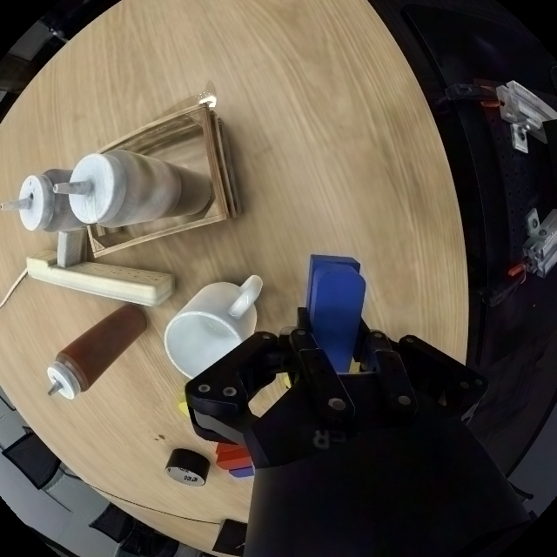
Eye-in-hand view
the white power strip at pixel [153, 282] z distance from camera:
23.8 cm
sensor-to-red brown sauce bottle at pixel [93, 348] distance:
19.1 cm
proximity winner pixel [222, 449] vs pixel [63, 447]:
pixel [222, 449]
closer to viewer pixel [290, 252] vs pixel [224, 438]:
pixel [224, 438]
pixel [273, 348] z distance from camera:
11.8 cm
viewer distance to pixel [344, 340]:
14.1 cm
